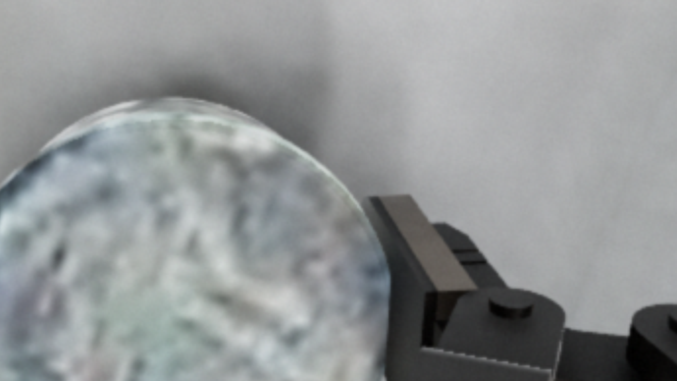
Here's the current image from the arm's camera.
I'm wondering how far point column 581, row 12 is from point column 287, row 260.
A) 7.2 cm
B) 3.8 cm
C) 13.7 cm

A)

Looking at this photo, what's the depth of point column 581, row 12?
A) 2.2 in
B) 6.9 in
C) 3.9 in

B)

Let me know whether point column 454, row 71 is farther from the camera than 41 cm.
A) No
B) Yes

A)

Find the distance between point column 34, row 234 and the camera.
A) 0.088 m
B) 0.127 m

B)

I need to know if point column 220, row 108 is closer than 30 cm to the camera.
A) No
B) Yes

B)

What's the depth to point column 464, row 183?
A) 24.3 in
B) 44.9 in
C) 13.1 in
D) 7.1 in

D)

